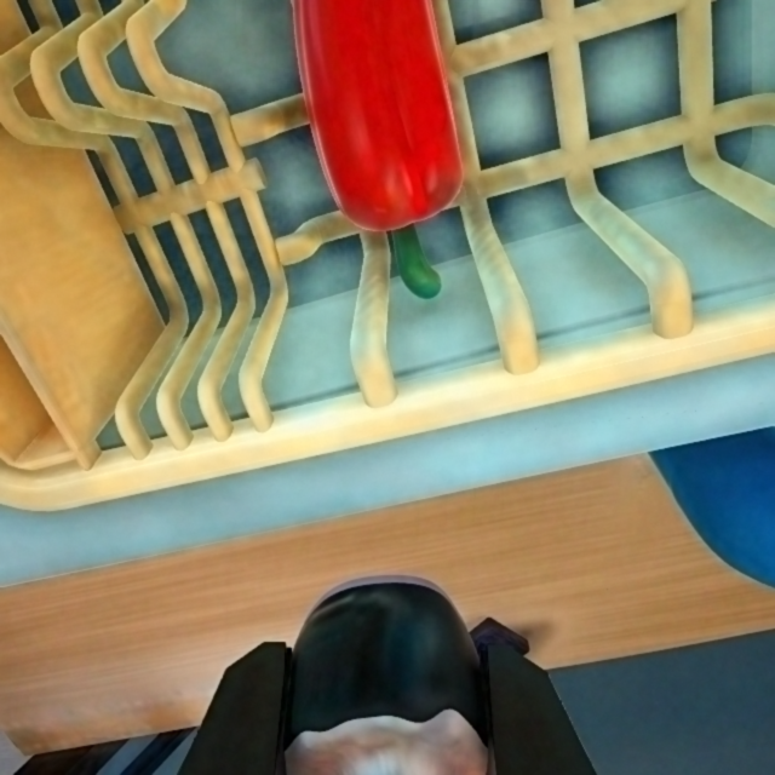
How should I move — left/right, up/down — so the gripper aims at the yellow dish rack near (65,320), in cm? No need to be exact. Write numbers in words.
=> Six centimetres left, six centimetres up.
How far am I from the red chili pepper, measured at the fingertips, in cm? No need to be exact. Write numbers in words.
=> Ten centimetres.
